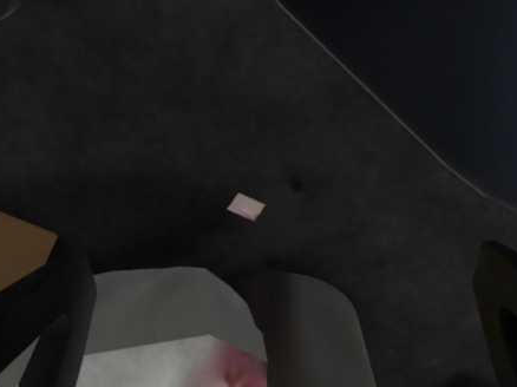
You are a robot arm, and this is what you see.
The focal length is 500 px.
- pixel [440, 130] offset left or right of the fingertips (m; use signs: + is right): +0.070
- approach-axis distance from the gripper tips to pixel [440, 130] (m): 0.110
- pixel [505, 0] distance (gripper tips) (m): 0.140
